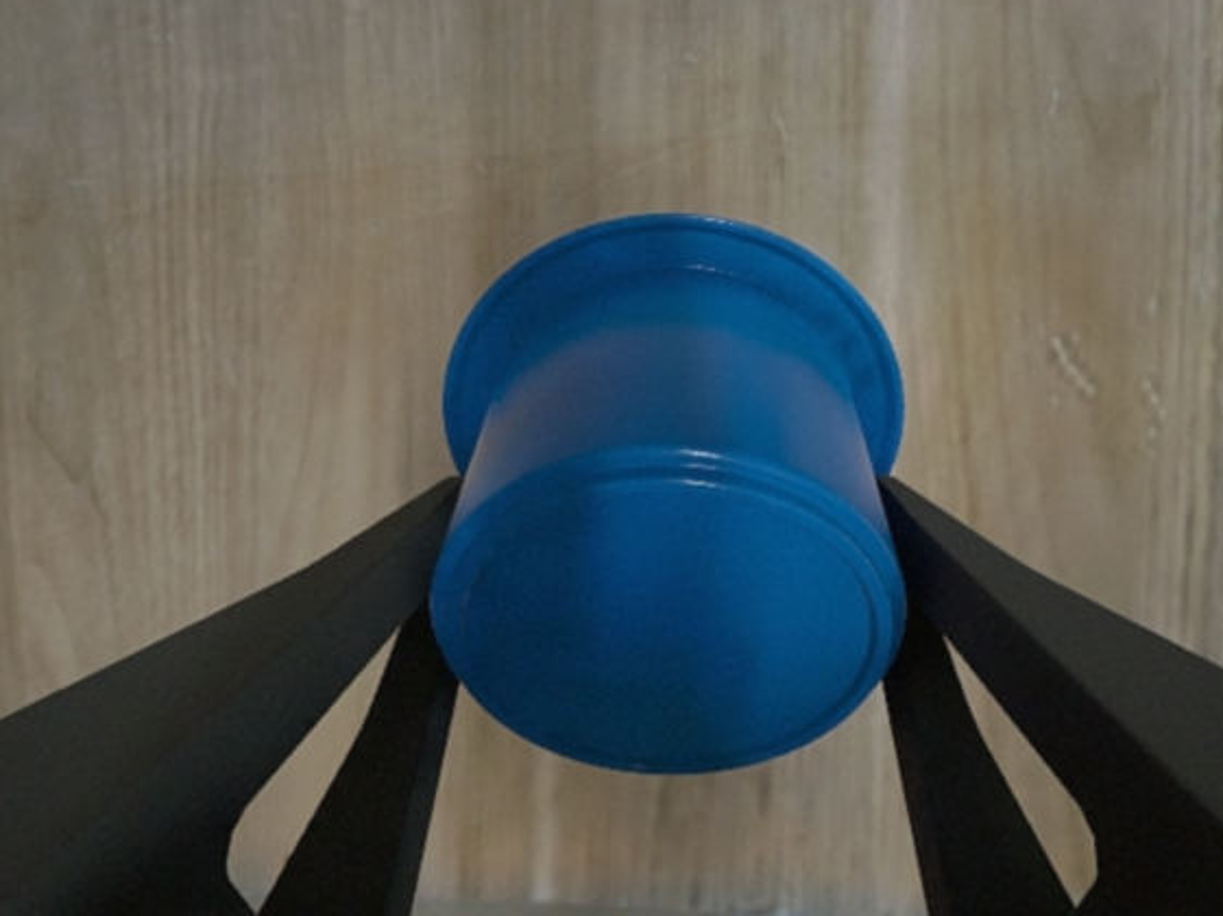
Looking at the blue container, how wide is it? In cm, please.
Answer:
About 4.9 centimetres
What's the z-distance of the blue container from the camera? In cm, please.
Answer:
About 7.8 centimetres
